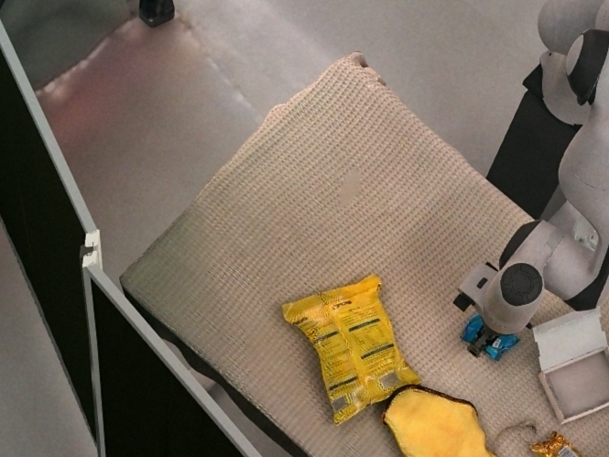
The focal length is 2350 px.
What's the distance from my viewpoint to the spot at pixel column 589, row 365? Reply in plain English. From the lens, the spot at pixel column 589, row 365 is about 417 centimeters away.
the white box at column 579, row 377 vs the spot at pixel column 10, row 102, which is further away
Reply in plain English. Of the white box at column 579, row 377 and the spot at pixel column 10, row 102, the camera is farther from the white box at column 579, row 377.
Is the folding screen at column 136, row 407 more distant from the camera than 680 centimeters? Yes or no? no
Guess how far the yellow cloth at column 440, row 427 is from the lens. Reply in plain English. Looking through the camera, the yellow cloth at column 440, row 427 is about 410 centimeters away.
Please tell me whether the spot at pixel column 26, row 99 or the spot at pixel column 350, row 179 is farther from the camera. Reply in plain English. In this photo, of the spot at pixel column 26, row 99 and the spot at pixel column 350, row 179, the more distant one is the spot at pixel column 350, row 179.
Estimate the distance between the camera and the yellow snack bag at column 347, row 347. Reply in plain English. The yellow snack bag at column 347, row 347 is at a depth of 410 centimeters.
Depth of the spot at pixel column 252, row 250 from the viewer? Reply in plain English. The camera sees the spot at pixel column 252, row 250 at a depth of 420 centimeters.
What's the camera depth reading for the spot at pixel column 301, row 178? Reply in plain English. The estimated depth of the spot at pixel column 301, row 178 from the camera is 424 centimeters.
